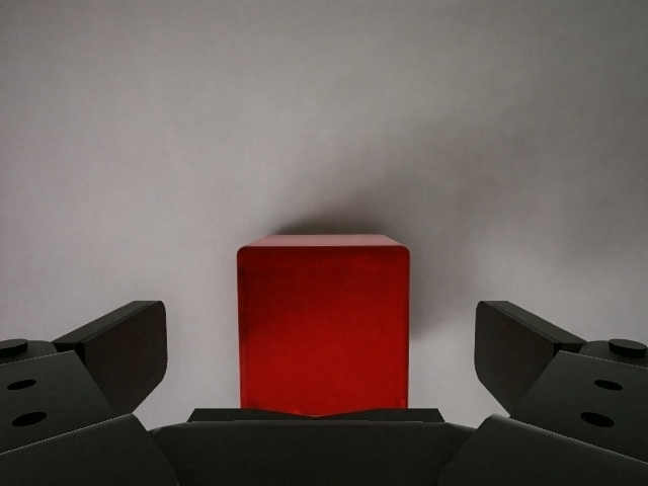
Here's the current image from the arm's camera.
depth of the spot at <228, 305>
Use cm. Approx. 15.5 centimeters.
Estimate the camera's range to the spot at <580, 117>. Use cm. Approx. 14.8 centimeters.
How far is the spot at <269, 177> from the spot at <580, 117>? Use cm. Approx. 11.7 centimeters.
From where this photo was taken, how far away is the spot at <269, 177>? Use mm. Approx. 151 millimeters.
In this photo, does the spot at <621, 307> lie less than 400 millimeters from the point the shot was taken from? Yes.
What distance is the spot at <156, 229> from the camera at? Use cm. Approx. 15.3 centimeters.
